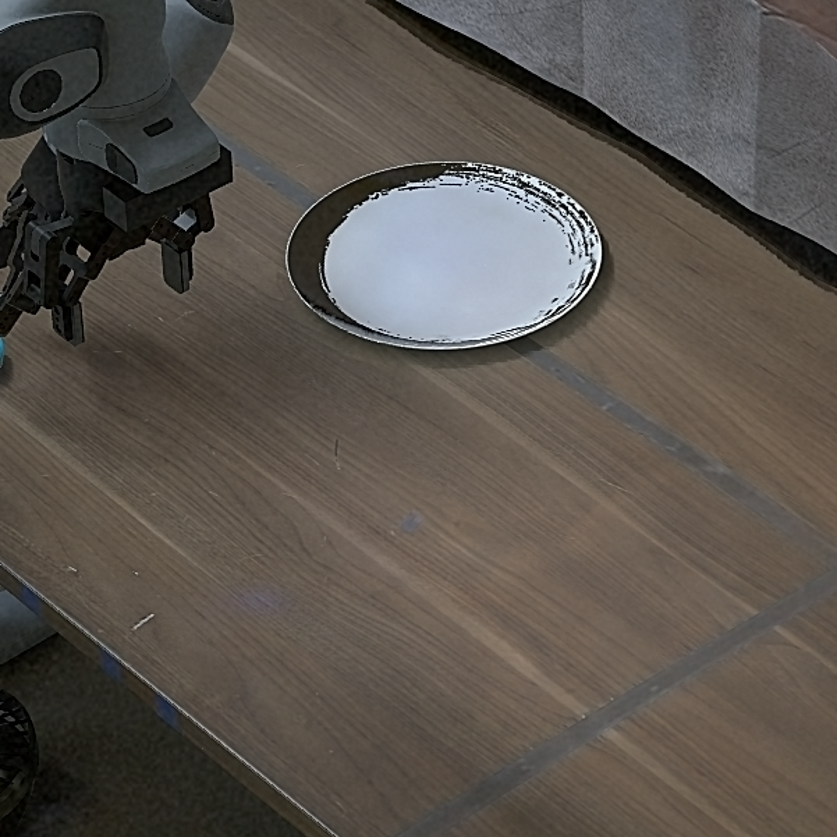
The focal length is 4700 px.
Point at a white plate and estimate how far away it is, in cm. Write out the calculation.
Pixel: (372, 249)
Edges: (285, 255), (601, 255)
Apparent size = 601 - 285 = 316 px
Physical size: about 26.1 cm
Distance = focal length * physical size / apparent size = 4700 * 26.1 / 316 = 388.2 cm
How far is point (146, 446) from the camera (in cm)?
371.0
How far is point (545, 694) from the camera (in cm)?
350.1
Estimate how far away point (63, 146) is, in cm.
319.3
